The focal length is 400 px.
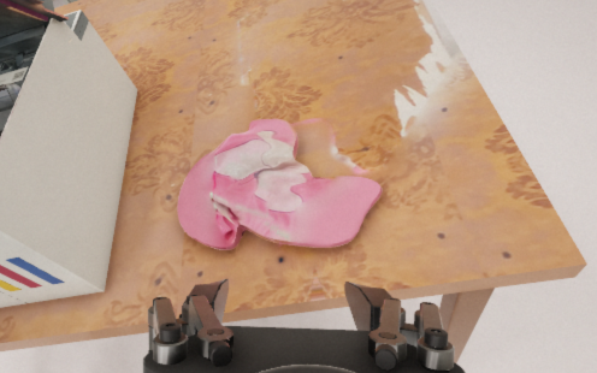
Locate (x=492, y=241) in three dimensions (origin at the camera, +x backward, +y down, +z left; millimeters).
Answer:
(-411, 54, -191)

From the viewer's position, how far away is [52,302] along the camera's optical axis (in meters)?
0.477

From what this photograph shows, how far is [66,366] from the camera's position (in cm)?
121.0

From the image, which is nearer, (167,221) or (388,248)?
(388,248)

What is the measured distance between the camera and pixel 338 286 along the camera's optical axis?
1.363ft

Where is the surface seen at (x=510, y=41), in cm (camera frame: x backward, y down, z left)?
(-159.3, -54.9, -79.9)

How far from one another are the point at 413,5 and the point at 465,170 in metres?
0.326

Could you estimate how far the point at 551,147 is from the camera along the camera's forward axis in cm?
130.1

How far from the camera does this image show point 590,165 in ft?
4.074

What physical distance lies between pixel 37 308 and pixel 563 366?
1.095 metres

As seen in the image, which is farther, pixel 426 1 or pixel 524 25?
pixel 524 25

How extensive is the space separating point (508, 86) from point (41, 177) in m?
1.508

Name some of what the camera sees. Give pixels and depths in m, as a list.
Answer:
- pink cloth (258,184): 0.463 m

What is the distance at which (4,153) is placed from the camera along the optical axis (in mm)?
364

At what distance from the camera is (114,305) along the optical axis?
0.457 metres

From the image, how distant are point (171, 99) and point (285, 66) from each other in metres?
0.199

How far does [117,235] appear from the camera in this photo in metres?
0.516

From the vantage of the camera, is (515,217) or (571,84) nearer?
(515,217)
